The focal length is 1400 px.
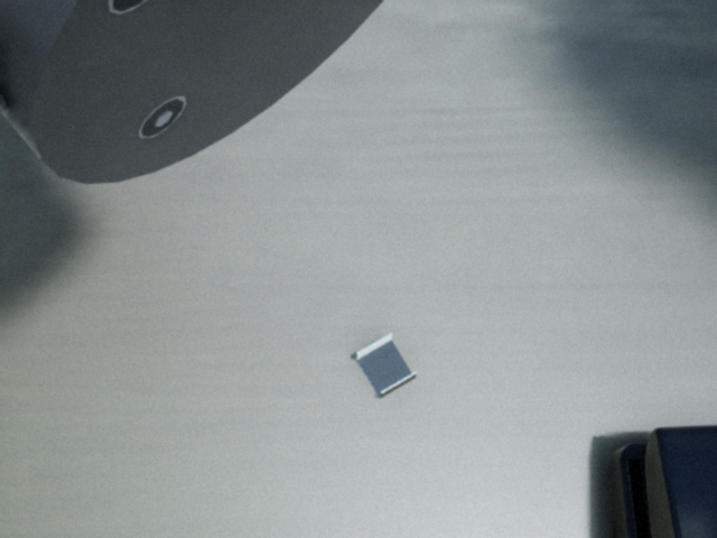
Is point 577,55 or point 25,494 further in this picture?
point 577,55

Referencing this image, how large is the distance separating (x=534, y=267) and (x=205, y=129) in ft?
0.71

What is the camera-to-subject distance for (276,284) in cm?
35.8

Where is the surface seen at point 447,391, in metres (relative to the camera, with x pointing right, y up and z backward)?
(0.022, -0.031, -0.351)

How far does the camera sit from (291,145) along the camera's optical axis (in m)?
0.37

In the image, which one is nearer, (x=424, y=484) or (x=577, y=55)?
(x=424, y=484)

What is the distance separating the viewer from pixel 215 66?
145 millimetres

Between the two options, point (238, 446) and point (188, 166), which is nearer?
point (238, 446)

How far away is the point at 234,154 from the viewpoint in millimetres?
369

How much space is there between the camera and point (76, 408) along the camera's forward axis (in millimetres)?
345

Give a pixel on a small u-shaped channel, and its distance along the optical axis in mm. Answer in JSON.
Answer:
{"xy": [382, 373], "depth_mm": 351}

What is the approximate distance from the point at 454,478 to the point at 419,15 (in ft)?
0.42

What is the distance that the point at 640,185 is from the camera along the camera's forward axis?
1.221ft

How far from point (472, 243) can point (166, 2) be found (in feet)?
0.80

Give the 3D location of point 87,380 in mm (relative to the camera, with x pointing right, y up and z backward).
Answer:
(-67, -28, -347)

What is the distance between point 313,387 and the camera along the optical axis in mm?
350

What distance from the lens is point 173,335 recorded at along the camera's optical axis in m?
0.35

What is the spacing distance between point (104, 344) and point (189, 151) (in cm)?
20.0
